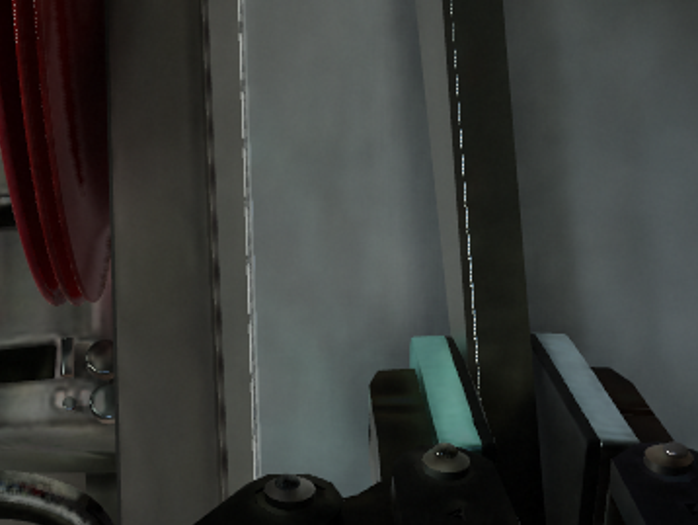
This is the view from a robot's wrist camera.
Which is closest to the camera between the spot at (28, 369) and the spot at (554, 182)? The spot at (554, 182)
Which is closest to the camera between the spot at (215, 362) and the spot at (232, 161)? The spot at (215, 362)
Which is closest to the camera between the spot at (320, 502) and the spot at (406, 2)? The spot at (320, 502)
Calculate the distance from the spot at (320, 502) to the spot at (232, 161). 36.1cm
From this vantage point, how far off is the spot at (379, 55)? 19.5cm
